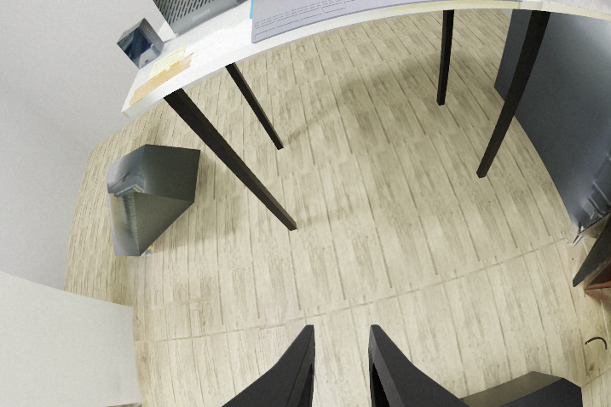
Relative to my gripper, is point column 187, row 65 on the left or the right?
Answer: left
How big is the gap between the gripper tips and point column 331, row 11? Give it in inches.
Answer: roughly 15.3in
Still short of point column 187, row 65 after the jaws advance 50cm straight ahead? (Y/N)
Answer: N
